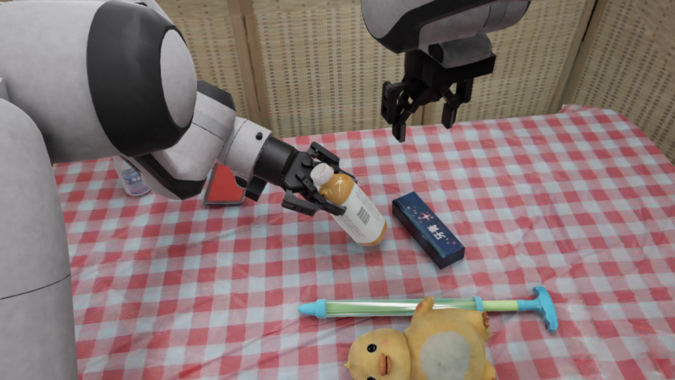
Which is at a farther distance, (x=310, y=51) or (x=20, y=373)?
(x=310, y=51)

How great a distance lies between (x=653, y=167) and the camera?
1.033 metres

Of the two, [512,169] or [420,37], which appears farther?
[512,169]

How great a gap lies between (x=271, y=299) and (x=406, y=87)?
42.2 cm

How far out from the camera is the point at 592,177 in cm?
101.4

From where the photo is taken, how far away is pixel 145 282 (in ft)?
2.795

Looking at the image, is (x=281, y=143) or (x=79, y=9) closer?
(x=79, y=9)

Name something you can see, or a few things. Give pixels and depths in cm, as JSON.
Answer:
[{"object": "orange juice drink bottle", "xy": [366, 216], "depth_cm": 83.5}, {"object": "dark blue box", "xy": [453, 251], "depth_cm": 83.6}, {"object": "green water gun", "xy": [396, 309], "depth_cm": 76.9}]

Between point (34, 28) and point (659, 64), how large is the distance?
133.6 cm

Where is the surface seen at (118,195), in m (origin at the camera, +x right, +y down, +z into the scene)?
(-0.467, 0.012, 1.014)

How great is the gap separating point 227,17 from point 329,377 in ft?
2.939

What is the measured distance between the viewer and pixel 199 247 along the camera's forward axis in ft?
2.972

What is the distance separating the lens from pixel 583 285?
0.823 m

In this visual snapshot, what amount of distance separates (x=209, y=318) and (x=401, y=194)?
17.67 inches

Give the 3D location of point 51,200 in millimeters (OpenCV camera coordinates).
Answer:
(-158, 6, 262)

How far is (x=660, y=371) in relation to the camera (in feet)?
2.335

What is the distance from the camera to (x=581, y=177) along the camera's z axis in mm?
1016

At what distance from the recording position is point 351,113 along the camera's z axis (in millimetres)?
1433
